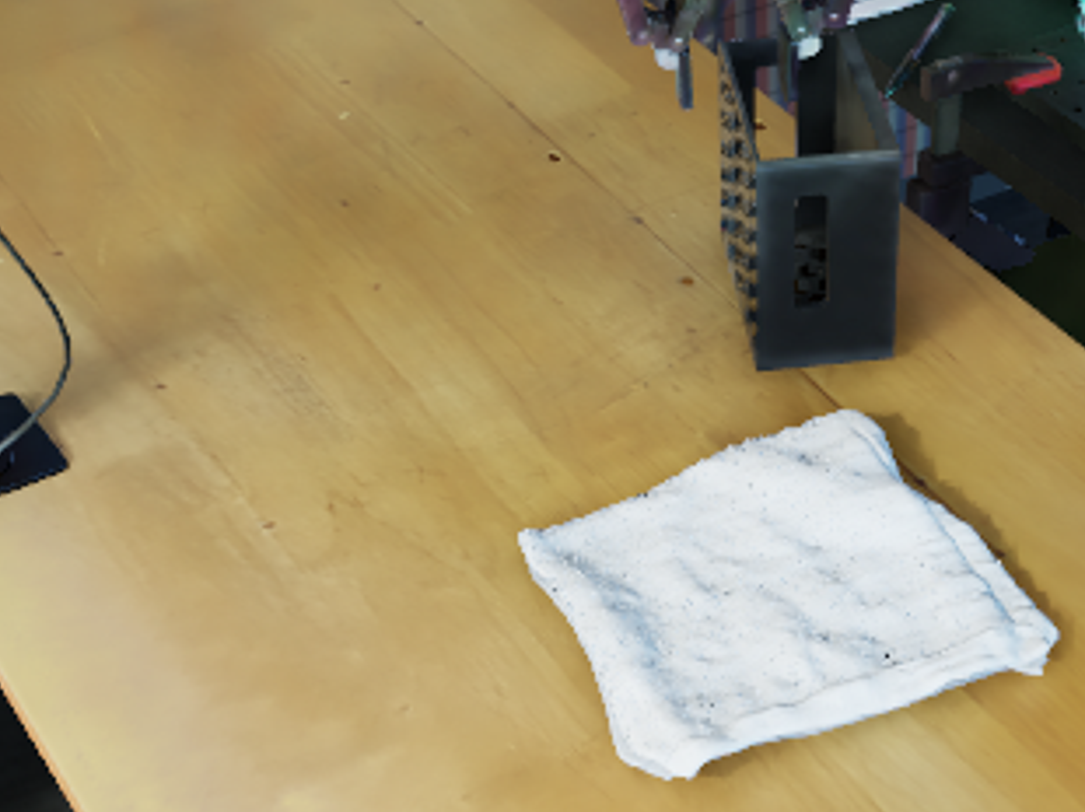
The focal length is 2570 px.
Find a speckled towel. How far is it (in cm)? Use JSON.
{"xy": [722, 649], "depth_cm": 122.8}
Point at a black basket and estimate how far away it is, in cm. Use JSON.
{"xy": [845, 173], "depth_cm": 135.2}
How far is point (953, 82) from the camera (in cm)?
169.9
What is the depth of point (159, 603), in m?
1.277
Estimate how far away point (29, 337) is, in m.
1.456
